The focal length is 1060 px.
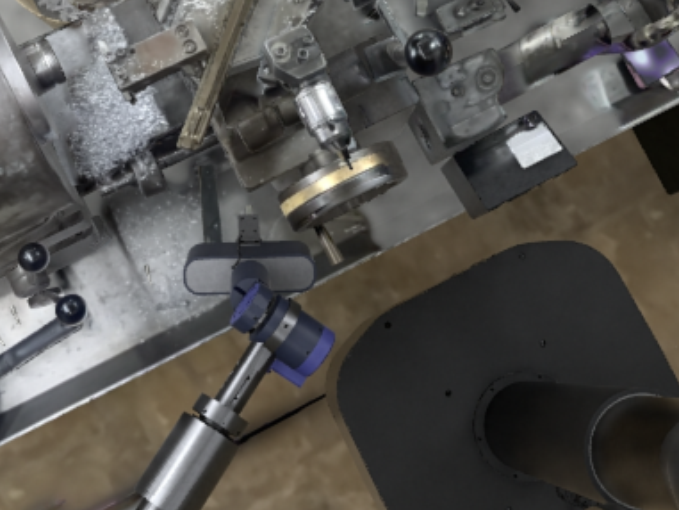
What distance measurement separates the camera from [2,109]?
1052mm

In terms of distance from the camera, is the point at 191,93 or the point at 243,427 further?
the point at 191,93

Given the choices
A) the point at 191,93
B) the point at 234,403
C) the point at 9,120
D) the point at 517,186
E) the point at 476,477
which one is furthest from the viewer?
the point at 476,477

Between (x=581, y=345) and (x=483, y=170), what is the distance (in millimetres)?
695

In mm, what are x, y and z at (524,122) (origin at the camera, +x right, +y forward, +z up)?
(235, 1347, 169)

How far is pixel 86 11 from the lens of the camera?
1.489 metres

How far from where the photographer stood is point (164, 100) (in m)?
1.295

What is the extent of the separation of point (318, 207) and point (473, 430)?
84.5cm

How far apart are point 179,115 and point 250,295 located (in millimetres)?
273

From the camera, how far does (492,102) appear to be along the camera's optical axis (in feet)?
4.384

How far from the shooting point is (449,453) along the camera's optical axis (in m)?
1.907

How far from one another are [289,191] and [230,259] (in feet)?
0.423

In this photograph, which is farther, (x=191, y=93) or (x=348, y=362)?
(x=348, y=362)

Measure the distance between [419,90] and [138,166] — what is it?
1.197 ft

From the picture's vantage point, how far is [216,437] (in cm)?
110.2

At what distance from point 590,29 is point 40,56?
71.6 centimetres

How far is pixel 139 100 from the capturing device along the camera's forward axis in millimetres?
1273

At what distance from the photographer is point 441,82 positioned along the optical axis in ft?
4.368

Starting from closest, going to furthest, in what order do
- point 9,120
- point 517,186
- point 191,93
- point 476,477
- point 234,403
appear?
point 9,120, point 234,403, point 191,93, point 517,186, point 476,477

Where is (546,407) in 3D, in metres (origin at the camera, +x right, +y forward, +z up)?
(0.301, 1.564, -0.221)

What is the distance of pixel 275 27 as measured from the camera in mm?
1155

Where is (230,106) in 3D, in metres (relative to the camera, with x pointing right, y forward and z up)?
(-0.120, 1.172, 0.165)
